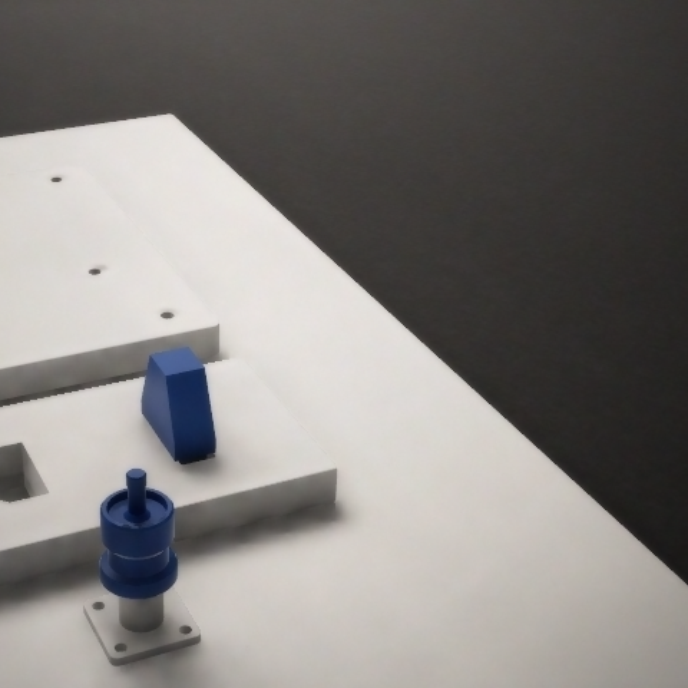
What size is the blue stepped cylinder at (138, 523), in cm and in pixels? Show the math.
Real span ~ 2.4 cm
Opposite edges: (138, 469), (138, 598)
Span in the image = 598 - 469 = 129 px
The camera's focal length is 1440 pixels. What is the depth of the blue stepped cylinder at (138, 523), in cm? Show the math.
Distance = focal length * real span / span in the image = 1440 * 2.4 / 129 = 26.8 cm
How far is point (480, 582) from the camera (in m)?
0.278
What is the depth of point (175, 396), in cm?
29.4
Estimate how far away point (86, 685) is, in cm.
25.2
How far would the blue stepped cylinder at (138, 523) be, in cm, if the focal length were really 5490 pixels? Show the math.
Distance = focal length * real span / span in the image = 5490 * 2.4 / 129 = 102.1 cm
